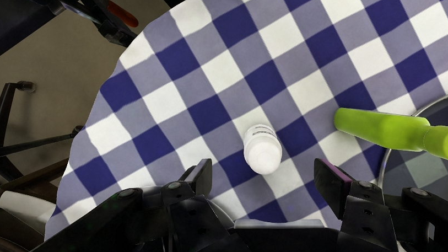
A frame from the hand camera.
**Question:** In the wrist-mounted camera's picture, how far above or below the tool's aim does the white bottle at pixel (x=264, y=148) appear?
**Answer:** up by 8 millimeters

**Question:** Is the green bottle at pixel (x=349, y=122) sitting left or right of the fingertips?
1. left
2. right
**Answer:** 2

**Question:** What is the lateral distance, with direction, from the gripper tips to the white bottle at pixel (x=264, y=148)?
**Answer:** right by 4 millimeters

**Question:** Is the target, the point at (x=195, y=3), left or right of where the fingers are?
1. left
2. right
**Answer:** 1

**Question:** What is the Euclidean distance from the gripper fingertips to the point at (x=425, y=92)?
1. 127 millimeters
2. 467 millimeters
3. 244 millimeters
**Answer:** 3

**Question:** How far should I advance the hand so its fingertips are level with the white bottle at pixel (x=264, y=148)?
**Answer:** 21 millimeters

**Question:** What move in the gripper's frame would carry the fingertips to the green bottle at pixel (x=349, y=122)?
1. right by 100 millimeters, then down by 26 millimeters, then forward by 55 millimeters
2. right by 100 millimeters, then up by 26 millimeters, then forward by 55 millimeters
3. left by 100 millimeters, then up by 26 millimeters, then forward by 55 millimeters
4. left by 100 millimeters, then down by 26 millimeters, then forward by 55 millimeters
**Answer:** 2

